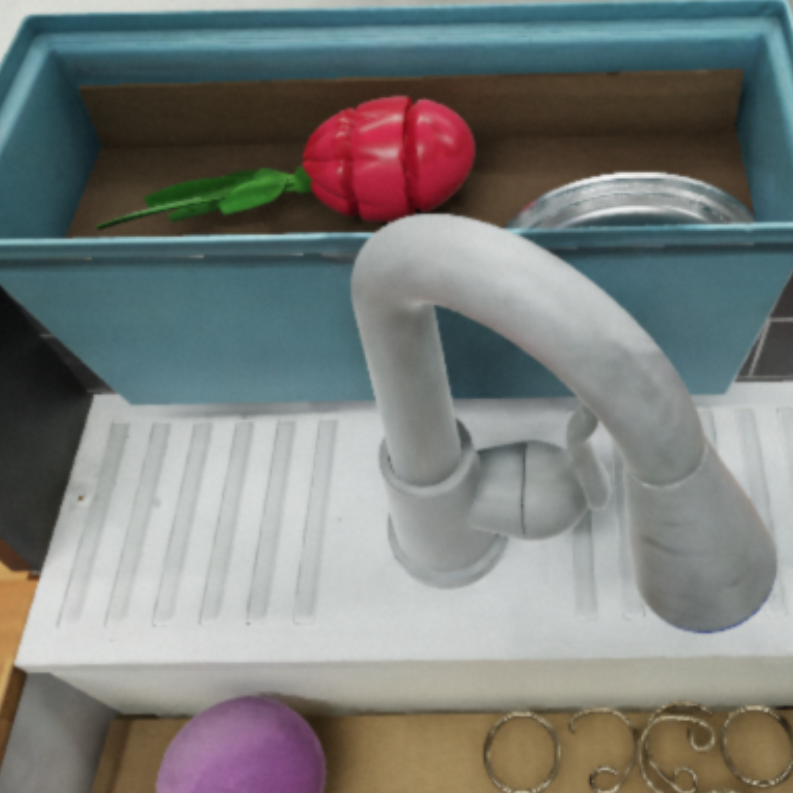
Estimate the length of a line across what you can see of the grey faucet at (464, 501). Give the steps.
Real size: about 4.8 cm
Opposite edges: (390, 511), (523, 494)
Size in the image = sqrt((523 - 390)^2 + (511 - 494)^2) = 134 px
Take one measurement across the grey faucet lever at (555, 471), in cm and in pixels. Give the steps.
Real size: about 2.9 cm
Opposite edges: (525, 471), (606, 471)
Size in the image = 606 - 525 = 81 px
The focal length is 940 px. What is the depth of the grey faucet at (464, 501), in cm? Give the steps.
Depth = focal length * real size / size in the image = 940 * 4.8 / 134 = 33.7 cm
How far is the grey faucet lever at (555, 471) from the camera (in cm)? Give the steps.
Depth = focal length * real size / size in the image = 940 * 2.9 / 81 = 33.7 cm
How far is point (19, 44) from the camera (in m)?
0.314
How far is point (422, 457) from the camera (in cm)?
29.8
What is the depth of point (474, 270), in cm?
18.9
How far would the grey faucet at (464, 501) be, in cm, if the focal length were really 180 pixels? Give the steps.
Depth = focal length * real size / size in the image = 180 * 4.8 / 134 = 6.4 cm
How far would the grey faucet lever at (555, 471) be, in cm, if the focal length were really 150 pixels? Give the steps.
Depth = focal length * real size / size in the image = 150 * 2.9 / 81 = 5.4 cm
